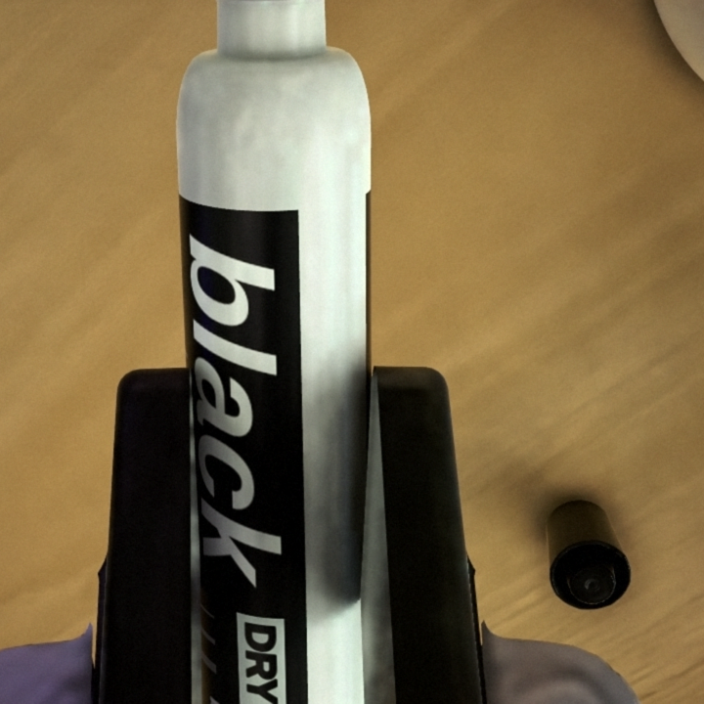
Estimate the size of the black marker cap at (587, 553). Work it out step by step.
Real span ≈ 2.7 cm
Endpoints: (584, 500), (592, 609)
Apparent span = √((592 − 584)² + (609 − 500)²) = 109 px
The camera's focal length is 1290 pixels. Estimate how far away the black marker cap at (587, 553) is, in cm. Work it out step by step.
Distance = focal length × real span / apparent span = 1290 × 2.7 / 109 = 32.0 cm
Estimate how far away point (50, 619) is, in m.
0.34
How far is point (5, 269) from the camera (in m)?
0.31
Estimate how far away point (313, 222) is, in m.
0.11
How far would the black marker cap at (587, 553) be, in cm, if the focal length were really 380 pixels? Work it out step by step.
Distance = focal length × real span / apparent span = 380 × 2.7 / 109 = 9.4 cm
